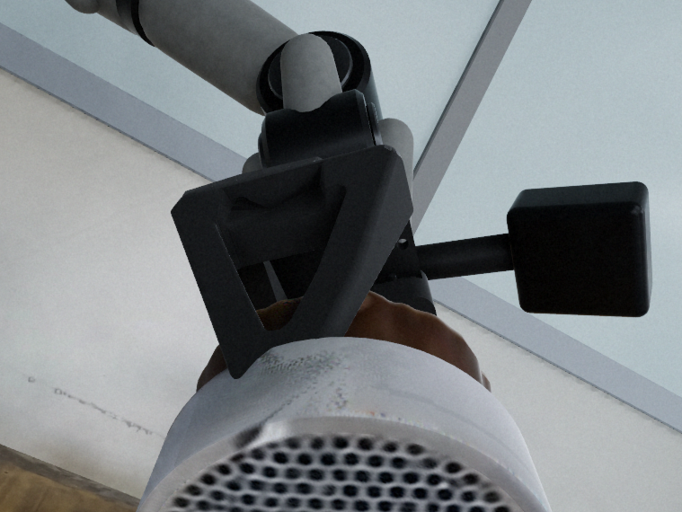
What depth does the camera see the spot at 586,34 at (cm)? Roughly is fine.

111 centimetres.

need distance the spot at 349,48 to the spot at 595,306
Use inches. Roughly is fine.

7 inches.

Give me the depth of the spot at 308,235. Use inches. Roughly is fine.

6 inches.

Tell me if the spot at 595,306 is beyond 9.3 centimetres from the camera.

Yes.

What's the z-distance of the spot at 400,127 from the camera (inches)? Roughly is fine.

11 inches.

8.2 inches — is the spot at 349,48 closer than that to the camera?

No.

